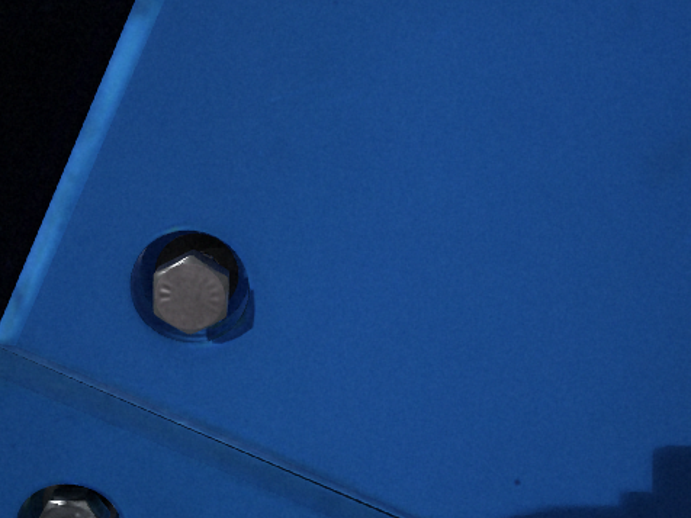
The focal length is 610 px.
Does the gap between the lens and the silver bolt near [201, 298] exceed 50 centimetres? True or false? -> false
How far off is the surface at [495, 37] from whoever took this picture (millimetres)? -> 195 millimetres
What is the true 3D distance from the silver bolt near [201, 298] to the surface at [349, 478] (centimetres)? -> 9.3 centimetres
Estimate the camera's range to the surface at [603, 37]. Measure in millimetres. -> 200 millimetres
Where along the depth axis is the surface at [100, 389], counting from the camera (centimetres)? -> 21.6 centimetres
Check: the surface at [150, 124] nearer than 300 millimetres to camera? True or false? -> true
